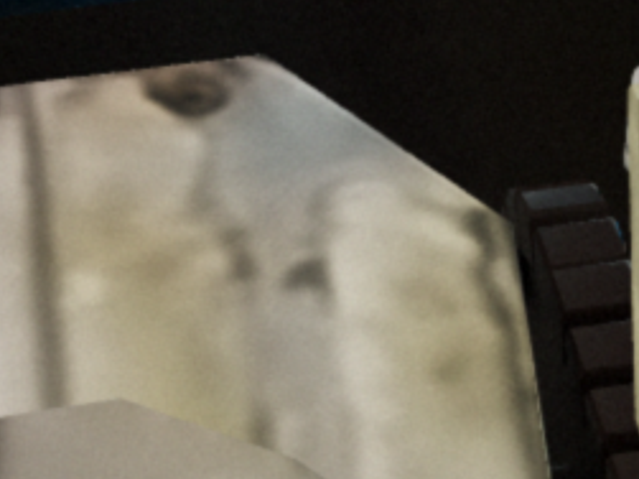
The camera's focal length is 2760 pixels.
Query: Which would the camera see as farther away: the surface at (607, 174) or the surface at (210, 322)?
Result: surface at (607, 174)
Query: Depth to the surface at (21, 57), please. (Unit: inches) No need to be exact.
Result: 80
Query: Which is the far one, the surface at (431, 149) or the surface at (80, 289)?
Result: surface at (431, 149)
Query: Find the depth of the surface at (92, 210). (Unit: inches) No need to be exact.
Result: 14
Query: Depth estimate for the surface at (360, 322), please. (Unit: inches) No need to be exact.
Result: 13
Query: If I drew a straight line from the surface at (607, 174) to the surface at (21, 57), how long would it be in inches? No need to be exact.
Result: 18
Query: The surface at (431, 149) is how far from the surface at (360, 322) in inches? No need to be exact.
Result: 62
